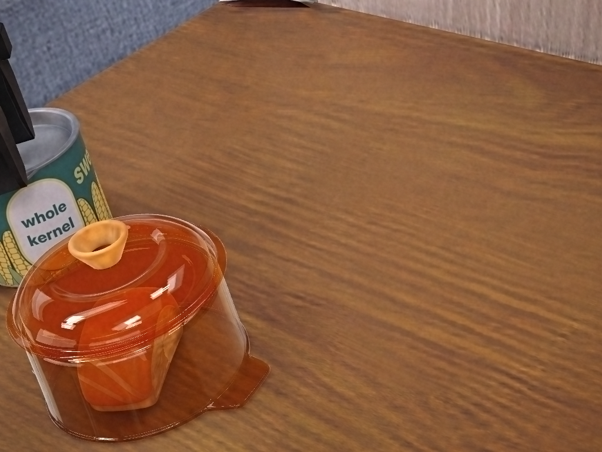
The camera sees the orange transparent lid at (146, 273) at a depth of 0.53 metres.
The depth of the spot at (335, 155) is 0.68 metres.
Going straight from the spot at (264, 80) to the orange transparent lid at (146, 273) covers 0.26 metres.
